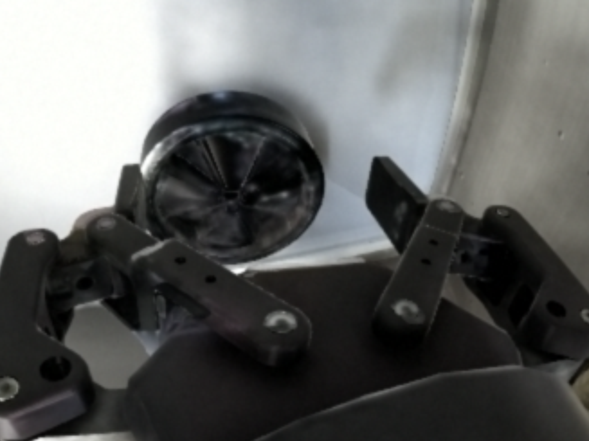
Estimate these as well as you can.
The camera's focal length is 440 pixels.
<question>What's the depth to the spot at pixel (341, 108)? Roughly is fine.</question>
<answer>20 centimeters.</answer>
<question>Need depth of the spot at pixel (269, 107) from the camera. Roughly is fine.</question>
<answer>It's about 18 centimeters away.</answer>
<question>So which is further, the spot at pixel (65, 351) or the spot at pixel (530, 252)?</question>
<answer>Farther: the spot at pixel (530, 252)</answer>
